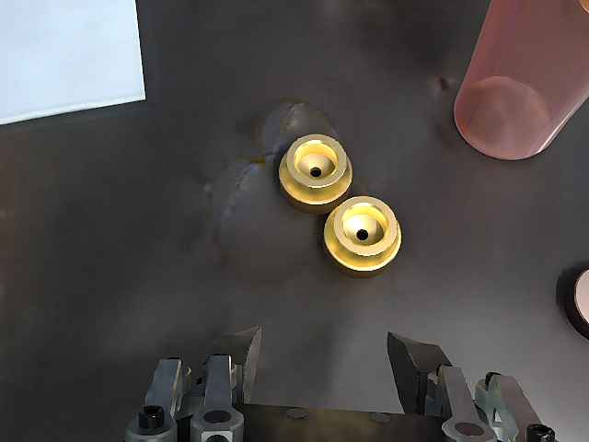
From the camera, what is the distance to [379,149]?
319 mm

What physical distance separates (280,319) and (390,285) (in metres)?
0.06

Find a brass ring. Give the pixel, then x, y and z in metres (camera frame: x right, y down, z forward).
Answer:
(375, 219), at (0.043, -0.001, 0.285)

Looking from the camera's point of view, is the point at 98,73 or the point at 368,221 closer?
the point at 368,221

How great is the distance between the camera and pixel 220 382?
12.9 centimetres

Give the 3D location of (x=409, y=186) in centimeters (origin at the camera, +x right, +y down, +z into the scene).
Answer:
(6.6, -2.0, 30.9)

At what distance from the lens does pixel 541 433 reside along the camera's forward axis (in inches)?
4.11

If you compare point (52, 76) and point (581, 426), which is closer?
point (581, 426)

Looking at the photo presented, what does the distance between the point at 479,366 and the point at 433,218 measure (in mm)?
81

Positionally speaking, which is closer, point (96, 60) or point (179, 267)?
point (179, 267)

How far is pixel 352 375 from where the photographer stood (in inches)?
10.55

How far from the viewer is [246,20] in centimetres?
35.9

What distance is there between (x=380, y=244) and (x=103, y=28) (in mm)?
235

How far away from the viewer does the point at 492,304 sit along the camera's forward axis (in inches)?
11.08

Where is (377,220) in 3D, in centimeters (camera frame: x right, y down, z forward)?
(4.4, 0.0, 28.5)

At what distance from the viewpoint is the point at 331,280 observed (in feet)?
0.94

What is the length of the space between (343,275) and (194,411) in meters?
0.15

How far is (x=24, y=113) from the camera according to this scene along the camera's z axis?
330 millimetres
